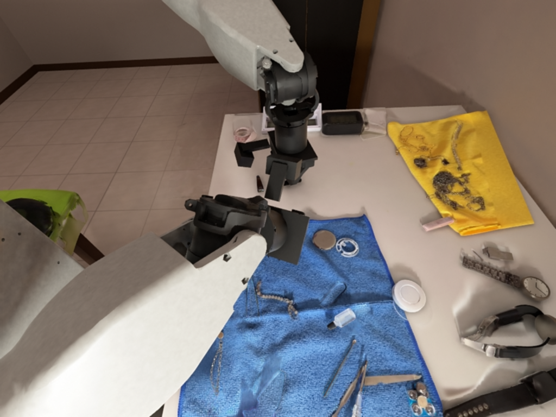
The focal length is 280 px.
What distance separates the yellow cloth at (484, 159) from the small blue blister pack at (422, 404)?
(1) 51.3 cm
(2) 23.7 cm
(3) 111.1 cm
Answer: 1
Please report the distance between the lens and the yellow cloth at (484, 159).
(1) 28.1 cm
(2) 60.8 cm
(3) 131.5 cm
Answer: 2
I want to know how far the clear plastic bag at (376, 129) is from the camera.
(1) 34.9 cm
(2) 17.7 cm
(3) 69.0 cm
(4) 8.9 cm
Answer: 3
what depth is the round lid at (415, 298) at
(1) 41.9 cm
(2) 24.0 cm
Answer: 1
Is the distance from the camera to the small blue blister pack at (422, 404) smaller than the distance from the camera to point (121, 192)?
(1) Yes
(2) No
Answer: 1
